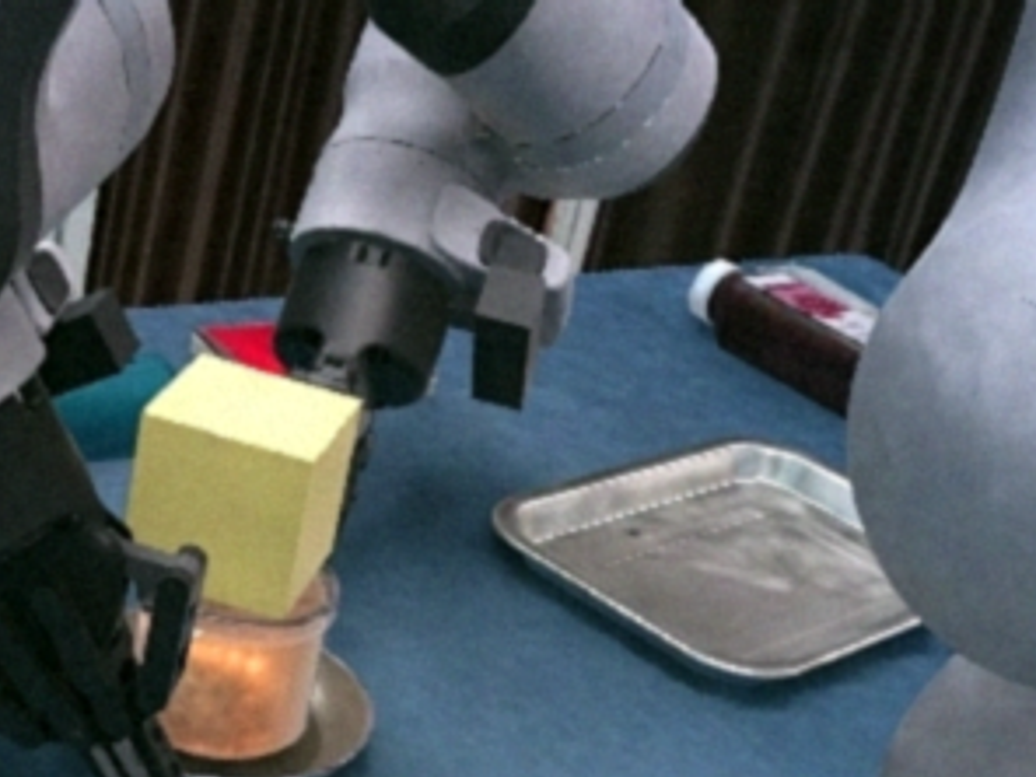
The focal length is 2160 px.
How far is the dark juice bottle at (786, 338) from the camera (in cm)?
144.0
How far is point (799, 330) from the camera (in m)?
1.337
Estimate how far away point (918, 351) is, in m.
0.405
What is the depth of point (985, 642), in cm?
41.4
